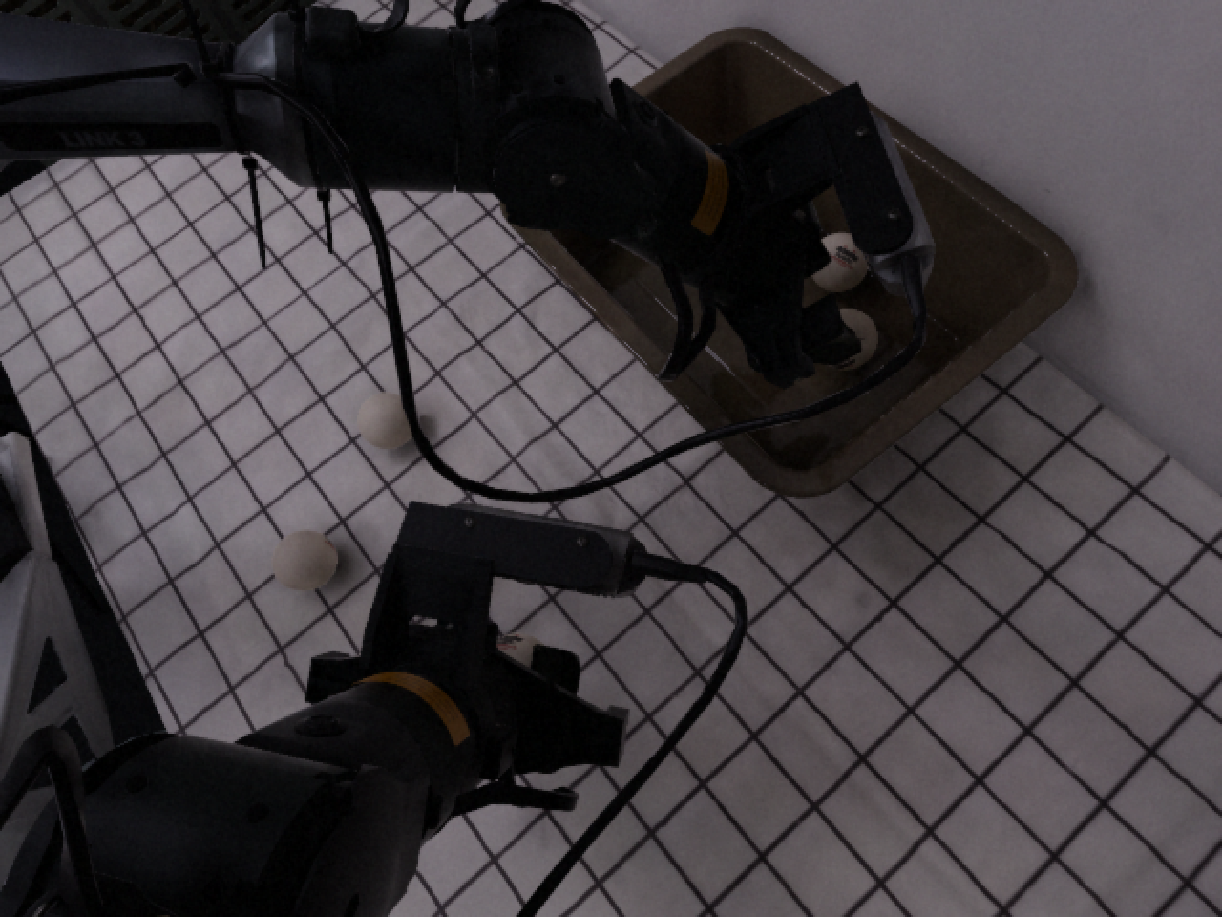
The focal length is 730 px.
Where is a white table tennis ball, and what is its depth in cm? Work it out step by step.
Location: (306, 572)
Edges: (282, 539), (326, 582)
Size in the image = sqrt((326 - 282)^2 + (582 - 539)^2) = 62 px
Physical size ≈ 3.9 cm
Depth = focal length * physical size / size in the image = 730 * 3.9 / 62 = 45.9 cm
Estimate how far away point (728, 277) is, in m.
0.35
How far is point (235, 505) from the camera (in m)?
0.53
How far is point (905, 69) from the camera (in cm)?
43.4
